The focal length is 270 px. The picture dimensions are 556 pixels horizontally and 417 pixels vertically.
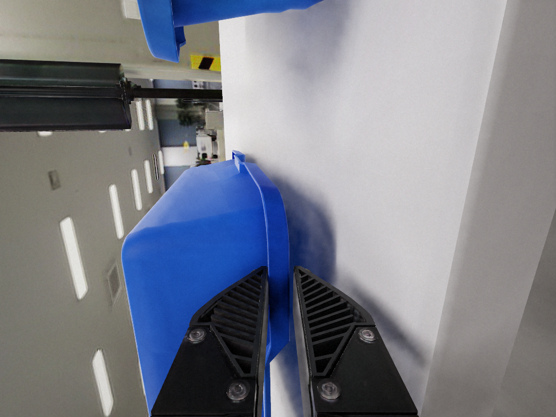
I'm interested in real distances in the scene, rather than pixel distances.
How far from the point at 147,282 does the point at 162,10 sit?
0.112 meters

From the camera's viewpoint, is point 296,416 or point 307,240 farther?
point 296,416

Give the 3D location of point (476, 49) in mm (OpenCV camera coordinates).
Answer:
(47, -37, 64)

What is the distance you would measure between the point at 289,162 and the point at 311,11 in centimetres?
9.0

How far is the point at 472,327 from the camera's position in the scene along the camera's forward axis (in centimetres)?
8.5

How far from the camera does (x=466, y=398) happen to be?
0.096 m

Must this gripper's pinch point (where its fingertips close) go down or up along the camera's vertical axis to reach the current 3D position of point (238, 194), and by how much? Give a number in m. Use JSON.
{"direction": "up", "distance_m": 0.048}

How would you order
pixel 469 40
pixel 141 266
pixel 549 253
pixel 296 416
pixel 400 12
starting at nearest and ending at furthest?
pixel 469 40, pixel 400 12, pixel 141 266, pixel 296 416, pixel 549 253

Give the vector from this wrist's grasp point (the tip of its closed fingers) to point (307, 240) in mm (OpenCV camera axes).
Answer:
(18, -19, 46)

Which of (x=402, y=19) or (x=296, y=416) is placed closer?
(x=402, y=19)

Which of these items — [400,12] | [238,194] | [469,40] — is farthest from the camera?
[238,194]

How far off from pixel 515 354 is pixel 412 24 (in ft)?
3.409

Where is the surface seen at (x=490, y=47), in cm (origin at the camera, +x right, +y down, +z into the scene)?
(4.8, -3.7, 6.1)

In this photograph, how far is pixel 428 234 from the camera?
0.082 meters

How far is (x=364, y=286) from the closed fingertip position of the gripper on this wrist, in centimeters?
3.9

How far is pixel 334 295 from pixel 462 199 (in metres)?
0.058

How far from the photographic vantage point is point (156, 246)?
5.10 inches

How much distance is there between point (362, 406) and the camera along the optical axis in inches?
2.49

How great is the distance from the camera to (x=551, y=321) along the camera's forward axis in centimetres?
67.6

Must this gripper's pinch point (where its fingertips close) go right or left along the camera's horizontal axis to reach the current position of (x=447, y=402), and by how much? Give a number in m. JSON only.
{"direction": "right", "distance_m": 0.057}

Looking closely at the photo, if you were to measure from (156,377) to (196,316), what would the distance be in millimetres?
86

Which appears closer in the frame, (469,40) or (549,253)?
(469,40)

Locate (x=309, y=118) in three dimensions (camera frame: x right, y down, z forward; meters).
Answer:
(0.019, -0.053, 0.158)

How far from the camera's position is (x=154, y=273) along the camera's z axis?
0.131 metres

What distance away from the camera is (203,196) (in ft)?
0.610

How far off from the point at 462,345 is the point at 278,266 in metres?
0.070

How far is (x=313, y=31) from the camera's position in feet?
0.476
